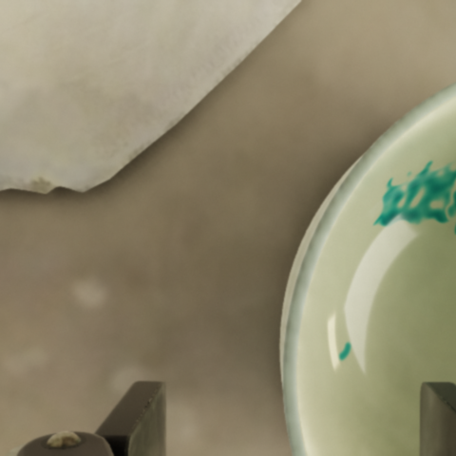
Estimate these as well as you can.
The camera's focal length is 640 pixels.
Along the approach axis, how far is point (8, 401) ahead of the jaws, in cm? Approx. 7.3cm.
Along the approach axis, how far is point (141, 158) ahead of the jaws, in cm? Approx. 7.8cm.
Gripper pointing at point (141, 158) with under 4cm of offset from its axis? No.
Point (8, 401): left or right of the hand? Left.
